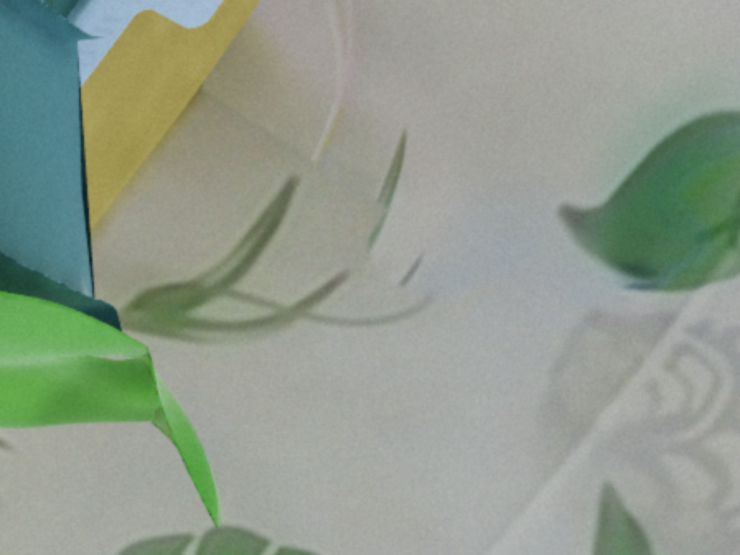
The spot at pixel 149,71 closer than 100 cm to the lens? Return a boolean. True
The spot at pixel 46,231 closer than 60 cm to the lens? Return a boolean. True
The spot at pixel 180,9 closer than 20 cm to the lens? Return a boolean. False
The spot at pixel 53,335 closer than 30 cm to the lens? Return a boolean. True
The spot at pixel 175,427 closer than 62 cm to the lens? Return a boolean. True
The spot at pixel 63,364 closer than 40 cm to the lens? Return a boolean. True
